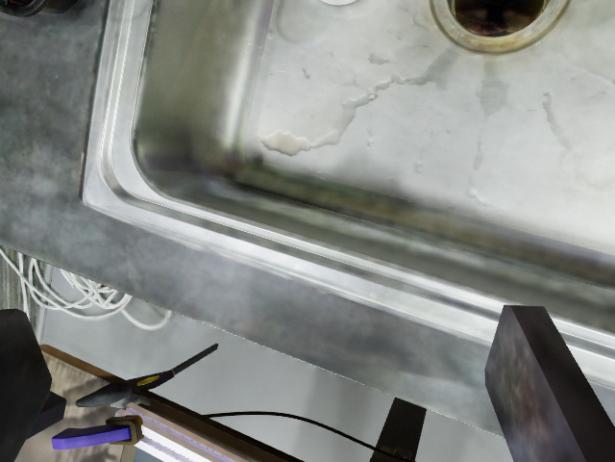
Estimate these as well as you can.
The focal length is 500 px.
**Question:** Check whether the distance from the camera to point (179, 206) exceeds 0.66 meters. Return JSON.
**Answer:** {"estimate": false}

**Question:** Point (52, 114) and point (522, 397): which one is nearer to the camera? Return JSON.
**Answer:** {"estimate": "point (522, 397)"}

**Question:** how far point (46, 187) from point (522, 397)
Give it in metres. Return JSON.
**Answer:** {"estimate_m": 0.447}

**Question:** Am I right that point (338, 330) is closer to the camera than point (455, 226), or not? Return JSON.
**Answer:** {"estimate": true}

**Question:** What distance separates point (46, 187) from the camera, in metres? Return JSON.
**Answer:** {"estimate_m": 0.438}

